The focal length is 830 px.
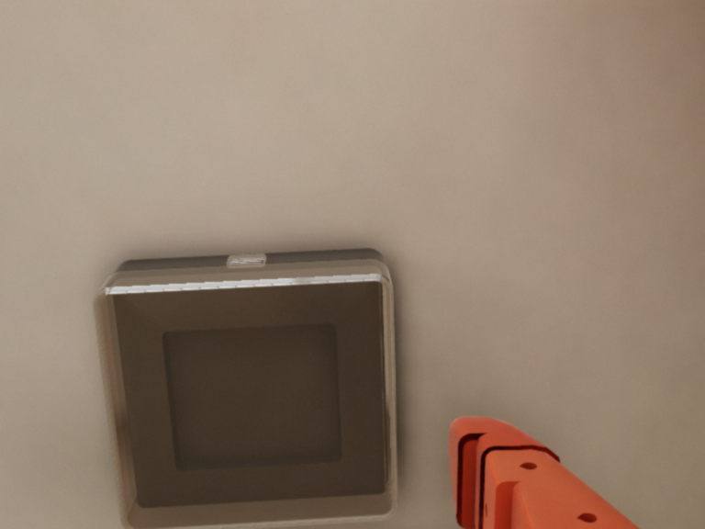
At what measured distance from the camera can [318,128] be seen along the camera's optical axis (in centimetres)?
13.4

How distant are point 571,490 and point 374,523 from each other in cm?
8.1

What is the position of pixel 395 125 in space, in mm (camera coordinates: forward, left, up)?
(134, -7, 23)

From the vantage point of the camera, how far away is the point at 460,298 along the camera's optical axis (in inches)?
5.61

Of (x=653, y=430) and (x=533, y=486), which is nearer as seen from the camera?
(x=533, y=486)

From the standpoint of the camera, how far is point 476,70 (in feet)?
0.435

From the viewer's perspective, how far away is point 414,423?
148mm

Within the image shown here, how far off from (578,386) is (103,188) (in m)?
0.089

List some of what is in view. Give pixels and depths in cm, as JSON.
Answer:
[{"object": "small black case", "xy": [242, 360], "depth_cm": 12.5}]

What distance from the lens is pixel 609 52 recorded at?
13.3 centimetres

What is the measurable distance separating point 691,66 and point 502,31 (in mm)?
32

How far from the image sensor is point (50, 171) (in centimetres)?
13.3

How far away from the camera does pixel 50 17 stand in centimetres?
12.7

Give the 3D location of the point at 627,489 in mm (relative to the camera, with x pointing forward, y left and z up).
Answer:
(154, -51, -42)

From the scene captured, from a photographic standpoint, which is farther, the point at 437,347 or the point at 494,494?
the point at 437,347

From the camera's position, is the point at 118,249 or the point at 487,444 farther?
the point at 118,249

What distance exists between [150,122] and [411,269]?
4.9 cm

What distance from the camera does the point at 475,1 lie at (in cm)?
13.0
